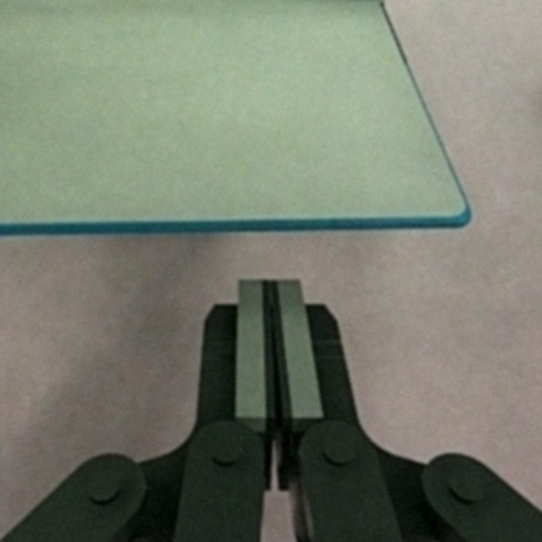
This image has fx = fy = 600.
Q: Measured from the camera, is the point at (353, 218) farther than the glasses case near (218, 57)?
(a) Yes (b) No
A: b
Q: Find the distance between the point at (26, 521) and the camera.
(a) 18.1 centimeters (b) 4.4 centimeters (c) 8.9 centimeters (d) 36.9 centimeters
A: c
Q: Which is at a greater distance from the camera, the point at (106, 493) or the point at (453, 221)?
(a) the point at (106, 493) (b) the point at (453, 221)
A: b
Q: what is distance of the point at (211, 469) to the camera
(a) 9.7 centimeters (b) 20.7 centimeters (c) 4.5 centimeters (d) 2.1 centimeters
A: a
